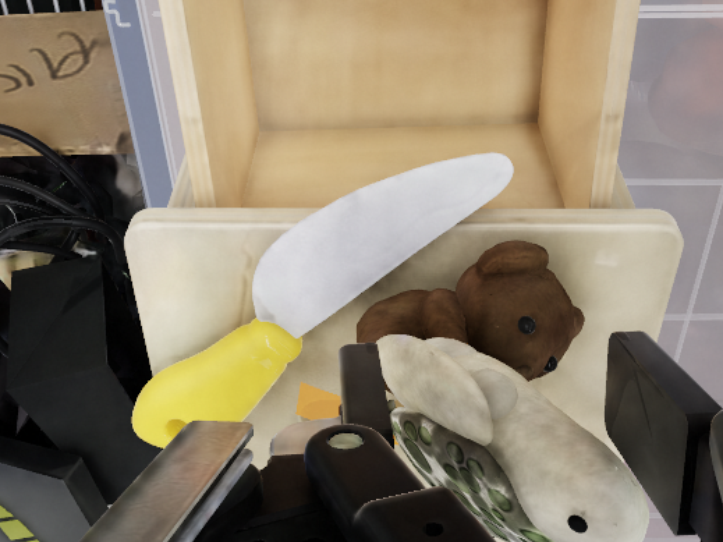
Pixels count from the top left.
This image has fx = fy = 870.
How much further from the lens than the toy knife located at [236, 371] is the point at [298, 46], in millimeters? 58 millimeters
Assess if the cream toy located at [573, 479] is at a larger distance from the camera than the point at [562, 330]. no
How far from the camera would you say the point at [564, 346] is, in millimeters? 224 millimeters
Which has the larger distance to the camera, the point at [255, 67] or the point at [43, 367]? the point at [43, 367]
